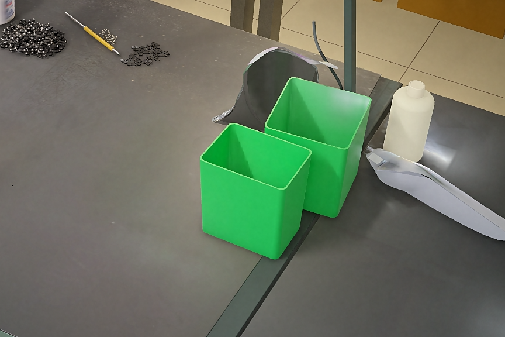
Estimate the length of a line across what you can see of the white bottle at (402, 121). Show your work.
True size ≈ 9.4 cm
Edge pixels: (388, 118), (428, 128)
Apparent size = √((428 - 388)² + (128 - 118)²) = 41 px
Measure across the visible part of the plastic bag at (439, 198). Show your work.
True size ≈ 6.9 cm
Edge pixels: (434, 209), (449, 182)
Apparent size = √((449 - 434)² + (209 - 182)²) = 31 px
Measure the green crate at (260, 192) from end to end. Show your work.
True size ≈ 23.9 cm
Edge pixels: (231, 243), (269, 135)
Apparent size = √((269 - 231)² + (243 - 135)²) = 114 px
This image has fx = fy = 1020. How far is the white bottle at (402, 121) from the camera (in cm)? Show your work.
Distance from the camera = focal length · true size / apparent size = 1020 · 9.4 / 41 = 233.9 cm
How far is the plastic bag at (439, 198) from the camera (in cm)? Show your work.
Distance from the camera = focal length · true size / apparent size = 1020 · 6.9 / 31 = 227.0 cm
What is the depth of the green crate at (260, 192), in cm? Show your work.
Distance from the camera = focal length · true size / apparent size = 1020 · 23.9 / 114 = 213.8 cm
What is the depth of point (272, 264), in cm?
211.1
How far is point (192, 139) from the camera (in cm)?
241.2
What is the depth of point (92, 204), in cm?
221.1
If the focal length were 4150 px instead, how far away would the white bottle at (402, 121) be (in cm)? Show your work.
Distance from the camera = focal length · true size / apparent size = 4150 · 9.4 / 41 = 951.5 cm
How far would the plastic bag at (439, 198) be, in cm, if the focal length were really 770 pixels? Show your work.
Distance from the camera = focal length · true size / apparent size = 770 · 6.9 / 31 = 171.4 cm
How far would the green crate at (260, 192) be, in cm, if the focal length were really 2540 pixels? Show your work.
Distance from the camera = focal length · true size / apparent size = 2540 · 23.9 / 114 = 532.5 cm
